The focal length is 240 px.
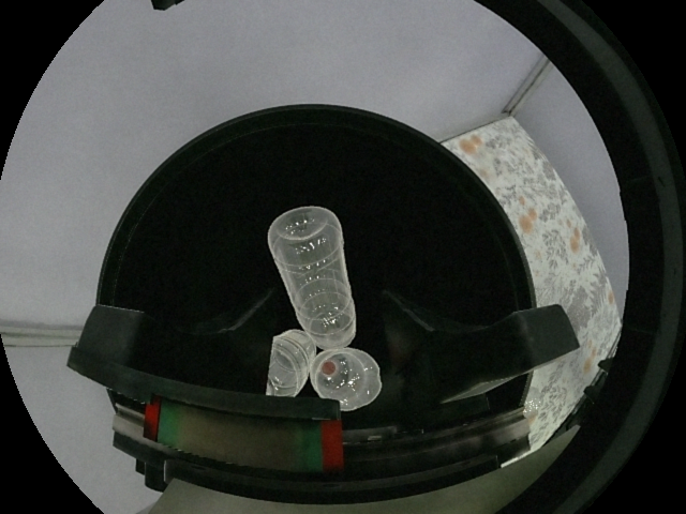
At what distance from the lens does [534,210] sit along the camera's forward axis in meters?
0.406

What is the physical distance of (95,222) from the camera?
0.175 meters

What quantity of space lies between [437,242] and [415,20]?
267 millimetres

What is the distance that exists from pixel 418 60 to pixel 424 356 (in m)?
0.360

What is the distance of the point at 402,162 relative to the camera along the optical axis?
0.424 ft

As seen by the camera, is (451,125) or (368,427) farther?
(451,125)

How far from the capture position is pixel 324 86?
231 mm

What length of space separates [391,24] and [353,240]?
26.1 cm

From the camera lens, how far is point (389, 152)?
0.419ft

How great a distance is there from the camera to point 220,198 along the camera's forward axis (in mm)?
153

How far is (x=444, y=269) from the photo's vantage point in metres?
0.164

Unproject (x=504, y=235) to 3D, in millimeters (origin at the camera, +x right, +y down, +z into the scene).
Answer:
(81, -11, 102)

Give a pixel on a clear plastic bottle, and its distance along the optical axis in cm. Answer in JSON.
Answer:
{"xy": [332, 366], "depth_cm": 19.8}

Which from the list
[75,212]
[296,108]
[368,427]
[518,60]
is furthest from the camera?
[518,60]

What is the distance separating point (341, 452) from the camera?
0.95 inches

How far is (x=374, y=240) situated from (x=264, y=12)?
9.41 inches

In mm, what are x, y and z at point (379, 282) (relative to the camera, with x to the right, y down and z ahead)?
(51, 34, 327)

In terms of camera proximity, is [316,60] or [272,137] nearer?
[272,137]
